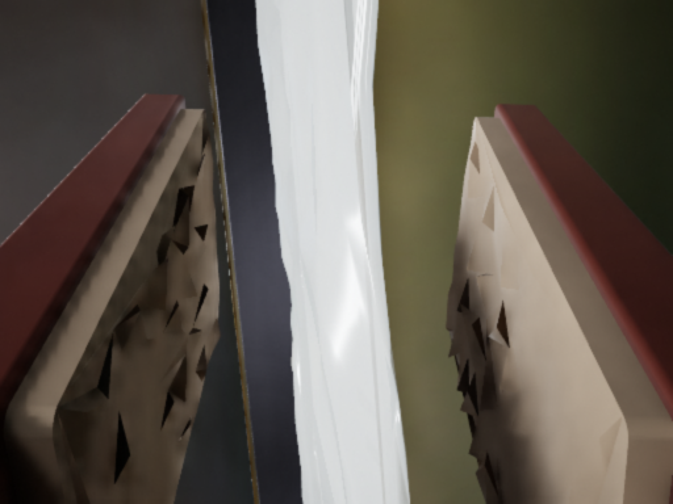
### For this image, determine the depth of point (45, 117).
0.197 m

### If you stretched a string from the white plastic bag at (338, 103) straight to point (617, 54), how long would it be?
0.040 m

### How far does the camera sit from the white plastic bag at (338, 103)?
0.080 m

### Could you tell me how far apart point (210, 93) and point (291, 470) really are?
0.136 m

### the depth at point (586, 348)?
0.034 m

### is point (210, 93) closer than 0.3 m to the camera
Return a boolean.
true

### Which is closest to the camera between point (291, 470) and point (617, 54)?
point (617, 54)

